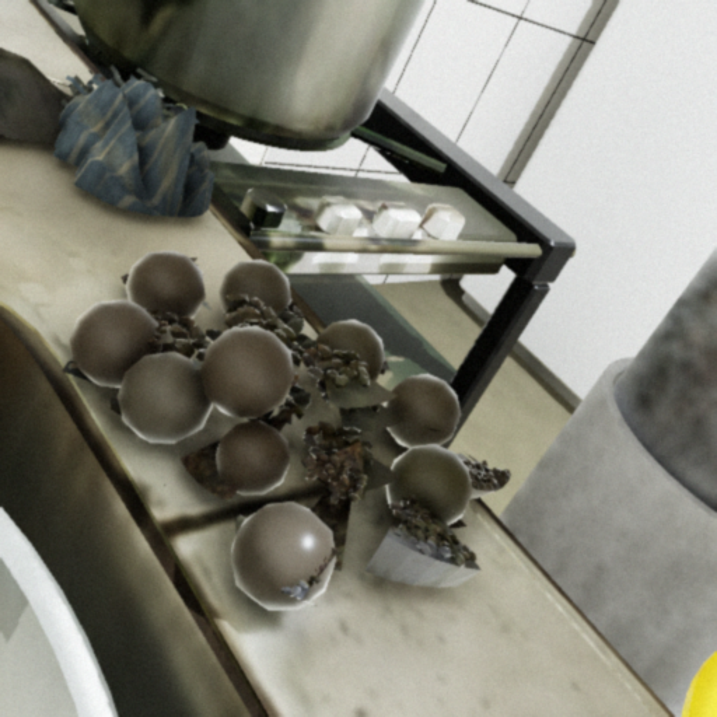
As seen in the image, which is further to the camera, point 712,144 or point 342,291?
point 712,144

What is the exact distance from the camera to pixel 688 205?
2018mm

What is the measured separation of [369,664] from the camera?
28.3 centimetres

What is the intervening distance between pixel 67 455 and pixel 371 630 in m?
0.133

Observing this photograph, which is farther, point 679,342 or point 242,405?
point 679,342

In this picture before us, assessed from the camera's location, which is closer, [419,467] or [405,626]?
[405,626]

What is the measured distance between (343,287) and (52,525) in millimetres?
835

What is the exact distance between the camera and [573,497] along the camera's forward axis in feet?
1.583

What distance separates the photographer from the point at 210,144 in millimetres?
981

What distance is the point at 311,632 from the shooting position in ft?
0.930

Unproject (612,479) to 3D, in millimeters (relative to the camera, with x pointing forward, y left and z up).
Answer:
(459, -140, -67)

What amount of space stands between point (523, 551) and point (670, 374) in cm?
14.7

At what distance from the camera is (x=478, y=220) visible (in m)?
0.924

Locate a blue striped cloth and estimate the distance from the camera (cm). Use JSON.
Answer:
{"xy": [98, 140], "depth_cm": 46.3}

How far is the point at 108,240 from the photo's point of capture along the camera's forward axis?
431 mm

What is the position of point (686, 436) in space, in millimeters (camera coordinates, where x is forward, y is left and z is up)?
(435, -172, -41)

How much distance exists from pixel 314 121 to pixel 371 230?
0.454 ft

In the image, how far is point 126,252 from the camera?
42.9 cm
